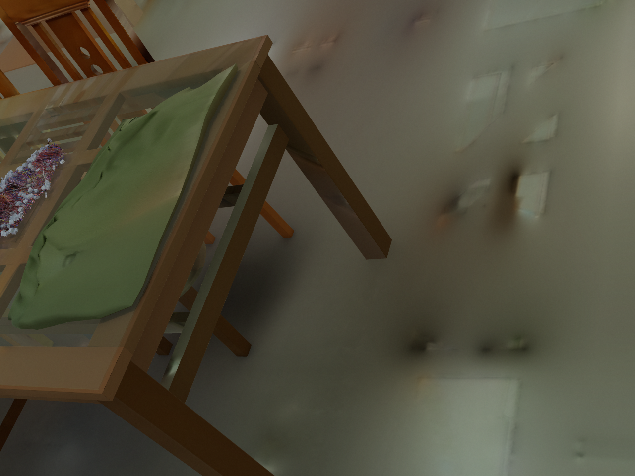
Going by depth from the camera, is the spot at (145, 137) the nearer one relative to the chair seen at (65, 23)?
Yes.
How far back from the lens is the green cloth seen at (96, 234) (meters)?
1.52 metres.
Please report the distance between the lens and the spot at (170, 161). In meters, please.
1.58 metres.
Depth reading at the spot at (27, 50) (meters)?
2.11 metres.
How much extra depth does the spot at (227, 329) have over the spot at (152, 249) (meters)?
0.75 metres.
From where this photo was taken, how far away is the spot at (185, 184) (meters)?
1.55 metres.
